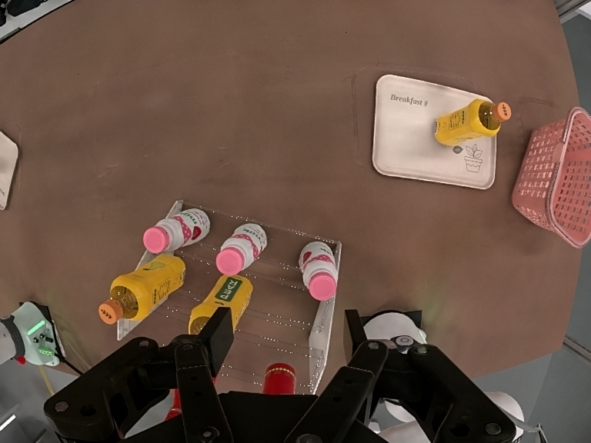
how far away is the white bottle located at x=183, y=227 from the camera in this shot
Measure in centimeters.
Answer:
47.8
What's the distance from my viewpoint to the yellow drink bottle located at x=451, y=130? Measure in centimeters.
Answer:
50.1
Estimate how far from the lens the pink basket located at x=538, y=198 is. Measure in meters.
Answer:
0.475
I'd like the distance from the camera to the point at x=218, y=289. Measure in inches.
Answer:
17.5
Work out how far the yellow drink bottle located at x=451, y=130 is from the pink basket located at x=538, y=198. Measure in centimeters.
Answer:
24.5
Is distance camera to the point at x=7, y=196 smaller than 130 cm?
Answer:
yes
